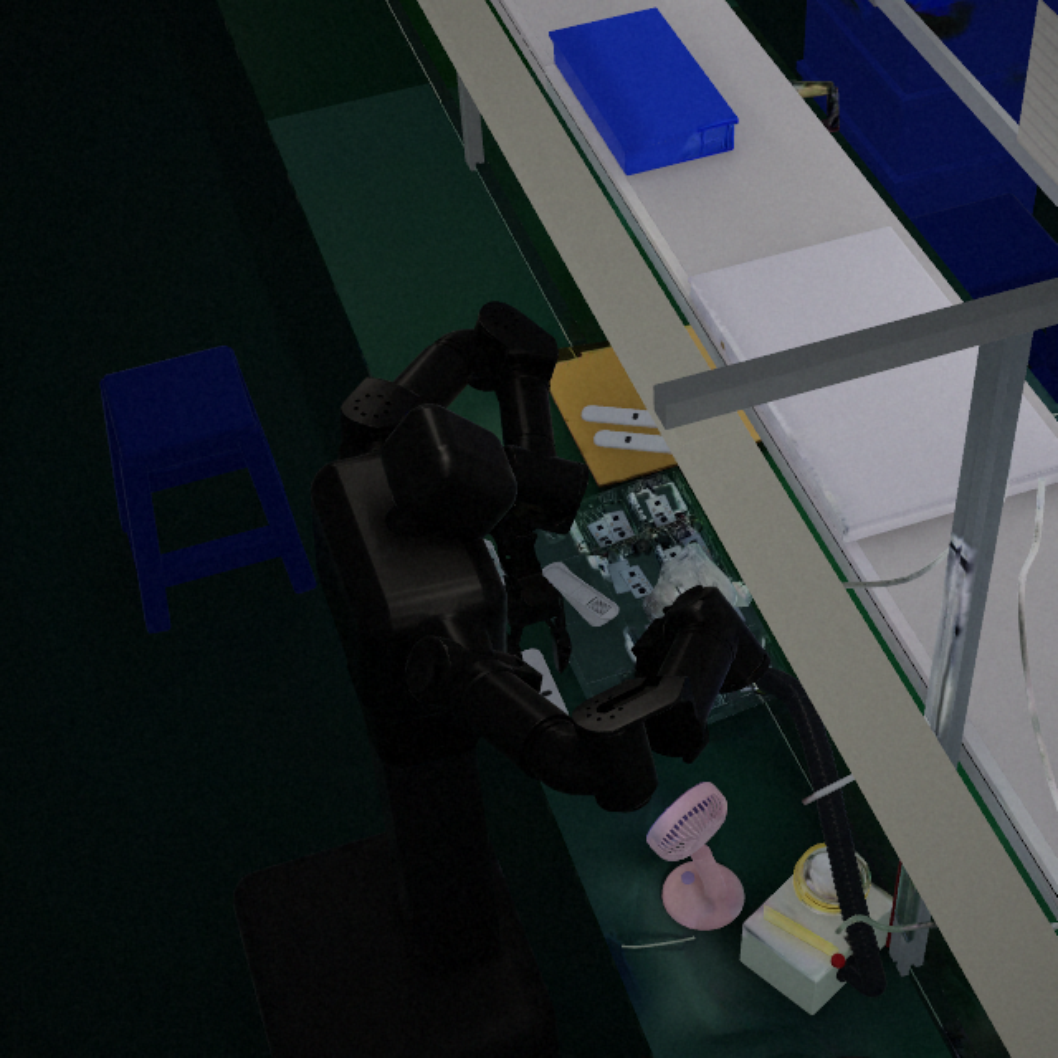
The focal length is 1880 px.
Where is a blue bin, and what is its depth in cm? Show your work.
Location: (673, 108)
Edges: (592, 122), (693, 57)
Size in the image = sqrt((693 - 592)^2 + (122 - 57)^2) = 120 px
Physical size: about 20.1 cm
Depth = focal length * physical size / size in the image = 1880 * 20.1 / 120 = 314.9 cm
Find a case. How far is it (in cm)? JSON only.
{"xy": [602, 609], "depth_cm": 293.8}
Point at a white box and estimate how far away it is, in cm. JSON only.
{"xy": [795, 959], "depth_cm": 241.5}
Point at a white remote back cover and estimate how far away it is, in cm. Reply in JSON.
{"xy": [635, 419], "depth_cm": 324.8}
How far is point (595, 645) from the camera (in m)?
2.928
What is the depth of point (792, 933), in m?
2.437
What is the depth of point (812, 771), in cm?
236.9
